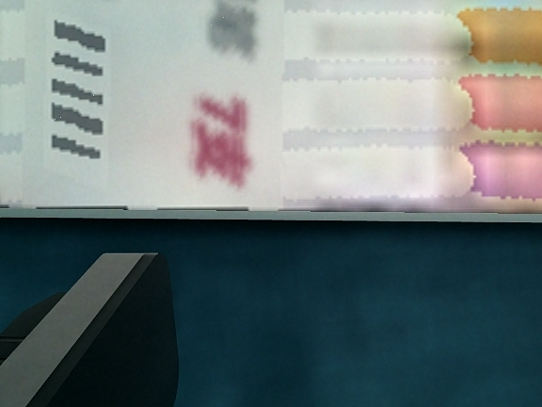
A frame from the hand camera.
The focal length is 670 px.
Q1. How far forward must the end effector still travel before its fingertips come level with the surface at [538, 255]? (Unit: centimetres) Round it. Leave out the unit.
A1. 5

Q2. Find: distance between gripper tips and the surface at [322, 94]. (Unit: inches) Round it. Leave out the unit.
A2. 2

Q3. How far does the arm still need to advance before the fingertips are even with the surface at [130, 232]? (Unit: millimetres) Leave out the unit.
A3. 52

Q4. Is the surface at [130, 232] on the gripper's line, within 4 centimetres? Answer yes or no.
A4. no

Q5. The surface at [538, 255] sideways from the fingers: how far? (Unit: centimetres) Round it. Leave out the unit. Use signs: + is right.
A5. +3

